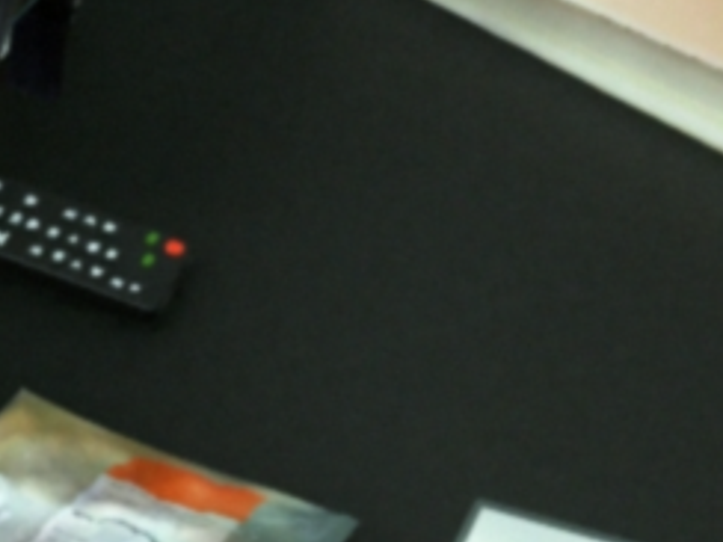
1. Tell me how far into the scene the point at (594, 330) sits, measured from the camera.
2.24 meters
2. Distance between the point at (546, 380) and the point at (365, 371) please
0.07 meters
3. What's the camera depth reading for the point at (365, 371)?
2.21 meters
4. Can you tell how far the point at (327, 232) is from the camera?
2.27 meters
5. So how far is the point at (570, 365) from the point at (371, 383)?
0.08 meters
